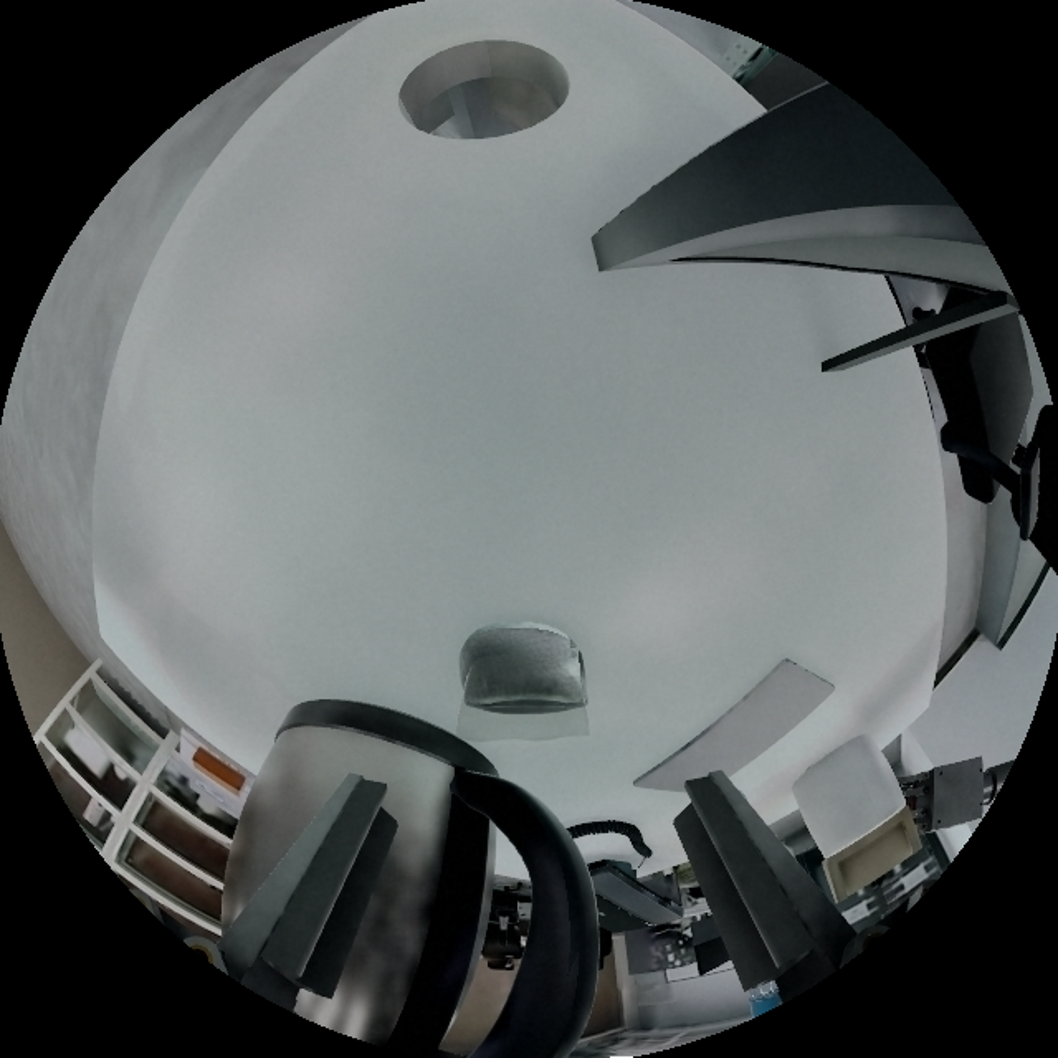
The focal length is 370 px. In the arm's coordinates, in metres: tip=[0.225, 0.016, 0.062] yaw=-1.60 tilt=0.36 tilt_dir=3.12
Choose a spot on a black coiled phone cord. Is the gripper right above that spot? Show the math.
Black coiled phone cord: at (645, 852)
Going straight down, the gripper lands at: (534, 670)
Gap right in the image ≈ 0.128 m
Gap up in the image ≈ -0.336 m
Image right, in the arm's axes = (cos(yaw), sin(yaw)) = (cos(-1.60), sin(-1.60)) = (-0.029, -1.000)
Image up, in the arm's axes = (-sin(yaw), cos(yaw)) = (1.000, -0.029)
Move = gap right × image right + gap up × image up = 0.128 × (-0.029, -1.000) + (-0.336) × (1.000, -0.029) = (-0.340, -0.118) m
New position = tip + move = (0.225, 0.016) + (-0.340, -0.118) = (-0.115, -0.102) m
Length of the move = √((-0.340)² + (-0.118)²) = 0.360 m
Lined up (within 0.02 m)? 0.360 ≥ 0.02, so no
